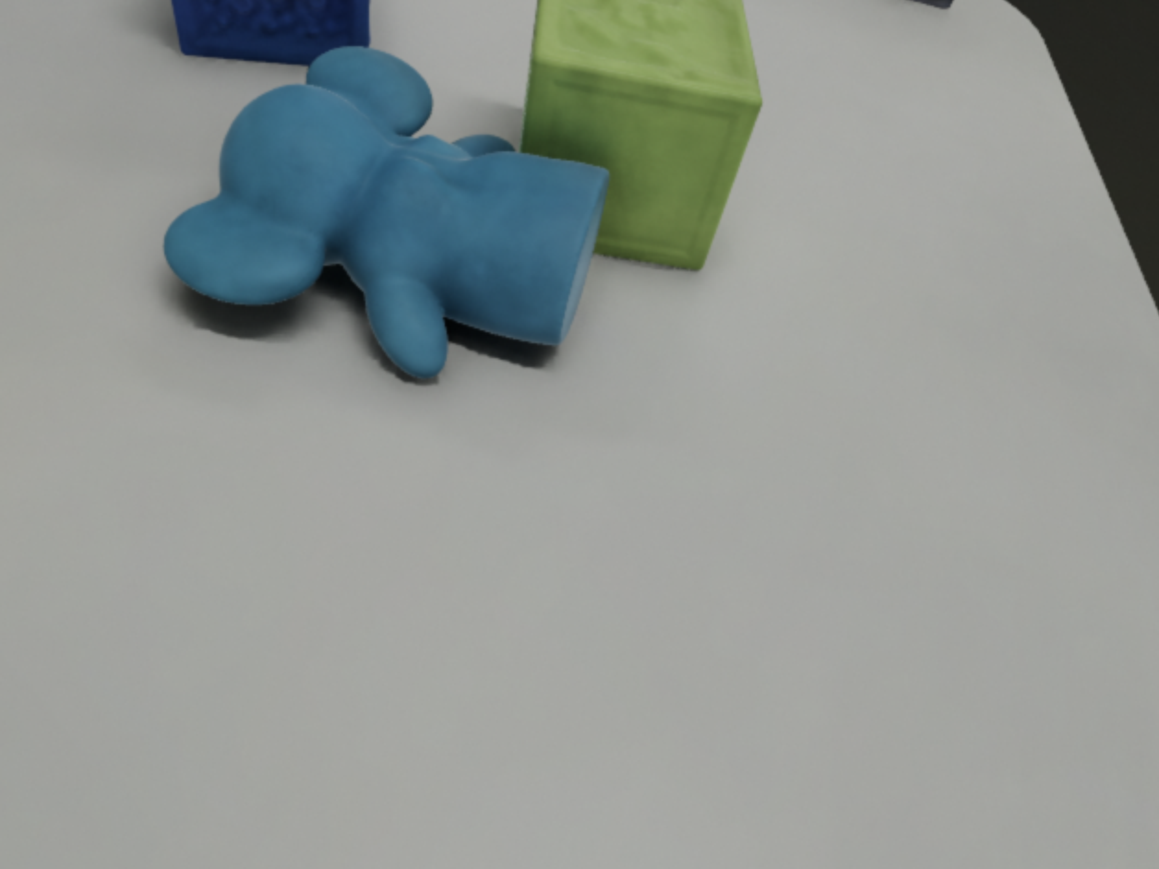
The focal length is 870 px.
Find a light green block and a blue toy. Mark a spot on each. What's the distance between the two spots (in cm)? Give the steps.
Light green block: pixel (609, 61), depth ≈ 19.7 cm
Blue toy: pixel (366, 170), depth ≈ 19.2 cm
Gap in the image plane ≈ 6.0 cm
Depth gap = 19.7 - 19.2 = 0.5 cm
Distance = sqrt(gap in the image plane^2 + depth gap^2) = sqrt(6.0^2 + 0.5^2) = 6.0 cm
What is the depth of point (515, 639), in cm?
16.5
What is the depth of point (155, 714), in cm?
14.4
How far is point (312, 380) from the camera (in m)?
0.193
